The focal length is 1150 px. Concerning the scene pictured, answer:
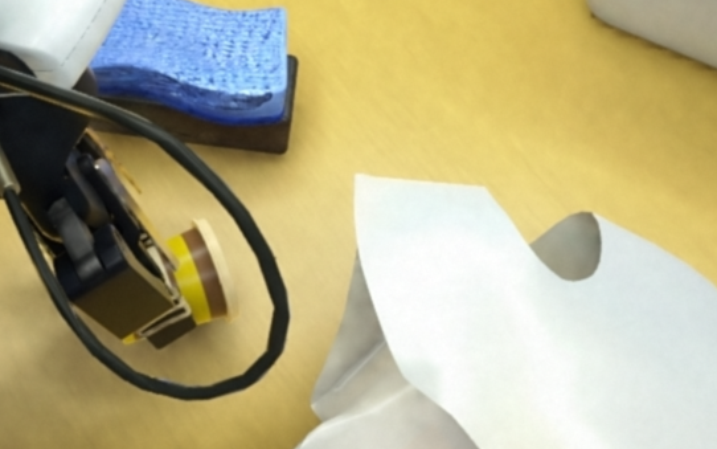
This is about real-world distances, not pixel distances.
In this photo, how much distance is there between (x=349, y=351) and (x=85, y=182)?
0.468ft

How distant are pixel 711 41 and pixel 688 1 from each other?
0.101 ft

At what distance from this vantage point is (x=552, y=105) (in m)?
0.682

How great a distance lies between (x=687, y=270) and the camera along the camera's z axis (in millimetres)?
458

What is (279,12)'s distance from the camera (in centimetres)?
61.2

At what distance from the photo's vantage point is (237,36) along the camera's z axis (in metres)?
0.599

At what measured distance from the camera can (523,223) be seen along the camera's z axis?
2.059 ft

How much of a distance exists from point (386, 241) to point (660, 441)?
0.366 feet

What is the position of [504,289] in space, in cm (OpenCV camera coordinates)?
(4.9, 2.2, 39.7)

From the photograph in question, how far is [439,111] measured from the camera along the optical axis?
0.664 metres

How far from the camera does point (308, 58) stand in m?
0.672

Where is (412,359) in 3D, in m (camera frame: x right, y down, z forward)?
(0.018, 0.045, 0.388)

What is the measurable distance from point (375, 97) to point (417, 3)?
0.086m

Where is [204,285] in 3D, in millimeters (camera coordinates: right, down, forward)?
(-70, 28, 515)

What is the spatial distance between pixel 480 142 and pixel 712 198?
13.1 cm

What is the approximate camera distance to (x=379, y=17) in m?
0.701

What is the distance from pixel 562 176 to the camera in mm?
651
